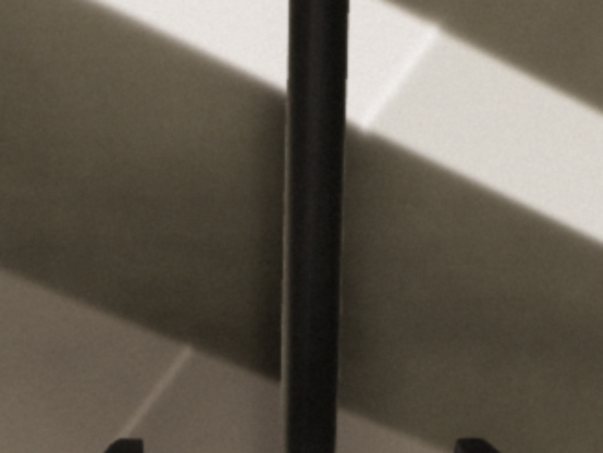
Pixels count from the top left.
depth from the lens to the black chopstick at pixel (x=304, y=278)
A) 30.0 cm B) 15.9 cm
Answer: B
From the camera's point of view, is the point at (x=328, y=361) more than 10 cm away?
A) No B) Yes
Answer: B
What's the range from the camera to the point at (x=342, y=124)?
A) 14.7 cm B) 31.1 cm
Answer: A
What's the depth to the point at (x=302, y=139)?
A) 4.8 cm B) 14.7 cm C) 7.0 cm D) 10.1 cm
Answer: B
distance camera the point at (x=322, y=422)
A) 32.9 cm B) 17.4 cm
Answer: B
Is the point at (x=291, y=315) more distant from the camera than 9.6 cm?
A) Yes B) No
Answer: A
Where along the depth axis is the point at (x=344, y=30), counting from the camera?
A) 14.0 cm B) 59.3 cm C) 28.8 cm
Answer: A
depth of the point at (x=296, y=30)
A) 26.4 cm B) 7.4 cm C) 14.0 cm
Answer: C
